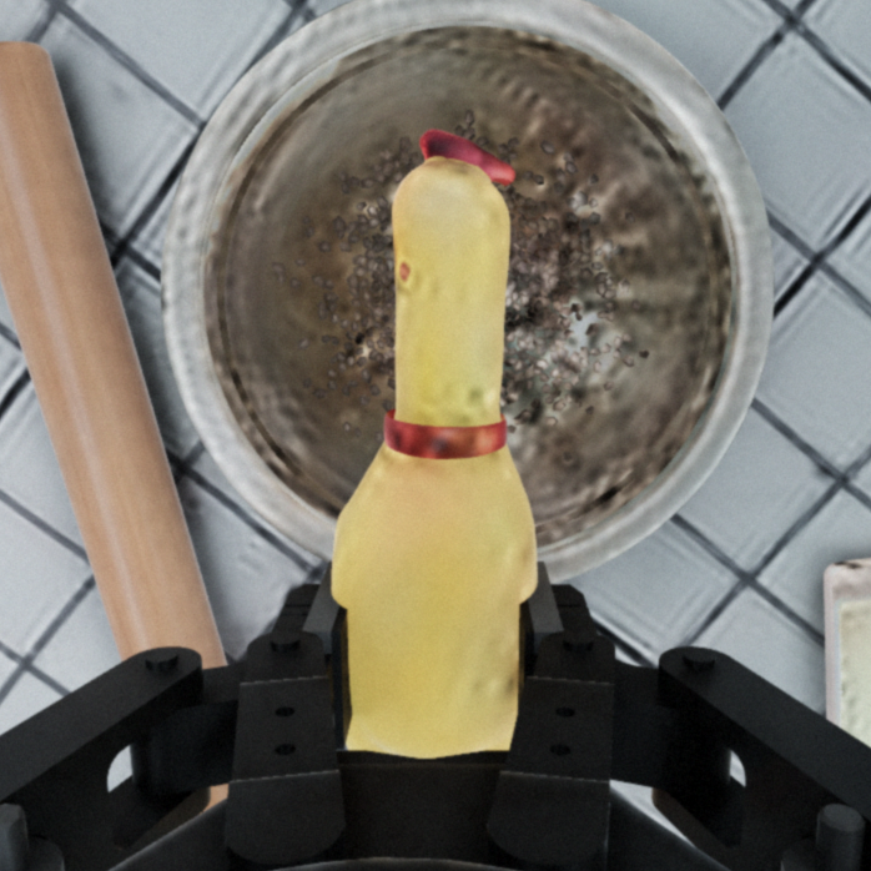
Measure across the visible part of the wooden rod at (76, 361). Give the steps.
Real span ≈ 2.6 cm
Opposite edges: (30, 376), (133, 343)
Span in pixels = √((133 − 30)² + (376 − 343)²) = 108 px
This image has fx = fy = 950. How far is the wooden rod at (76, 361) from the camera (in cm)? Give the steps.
Distance from the camera = focal length × real span ÷ span in pixels = 950 × 2.6 ÷ 108 = 22.9 cm
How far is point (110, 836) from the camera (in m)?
0.131
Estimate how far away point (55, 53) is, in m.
0.238
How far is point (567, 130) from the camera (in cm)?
22.5
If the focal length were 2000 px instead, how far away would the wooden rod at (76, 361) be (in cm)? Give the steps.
Distance from the camera = focal length × real span ÷ span in pixels = 2000 × 2.6 ÷ 108 = 48.1 cm
